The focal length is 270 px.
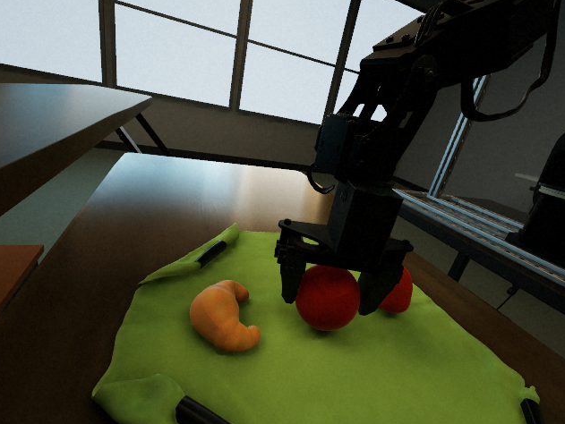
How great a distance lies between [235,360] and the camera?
0.581 feet

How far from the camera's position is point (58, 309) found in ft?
0.621

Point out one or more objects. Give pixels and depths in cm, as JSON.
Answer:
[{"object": "toy croissant", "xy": [221, 309], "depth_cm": 18.4}, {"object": "red toy radish", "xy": [331, 309], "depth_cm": 19.0}]

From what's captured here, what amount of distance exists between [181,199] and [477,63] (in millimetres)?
378

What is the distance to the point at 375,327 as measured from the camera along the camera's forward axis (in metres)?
0.230

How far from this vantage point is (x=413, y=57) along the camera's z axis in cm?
13.7

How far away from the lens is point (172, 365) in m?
0.165

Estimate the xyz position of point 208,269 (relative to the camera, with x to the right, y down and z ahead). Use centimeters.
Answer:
(-7.3, 5.6, 26.1)

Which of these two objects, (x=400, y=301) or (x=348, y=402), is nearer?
(x=348, y=402)

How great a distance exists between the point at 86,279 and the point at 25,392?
94 millimetres

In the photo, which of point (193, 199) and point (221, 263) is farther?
point (193, 199)

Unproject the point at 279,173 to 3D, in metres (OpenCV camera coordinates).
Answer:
(-0.007, -0.099, 0.691)

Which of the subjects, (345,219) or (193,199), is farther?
(193,199)

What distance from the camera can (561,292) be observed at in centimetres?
32.2

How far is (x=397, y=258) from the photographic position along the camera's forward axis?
197 millimetres

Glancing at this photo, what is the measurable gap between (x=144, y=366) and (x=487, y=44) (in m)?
0.267

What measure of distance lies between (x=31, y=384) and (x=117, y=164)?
17.71 inches

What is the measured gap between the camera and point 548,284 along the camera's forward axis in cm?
33.6
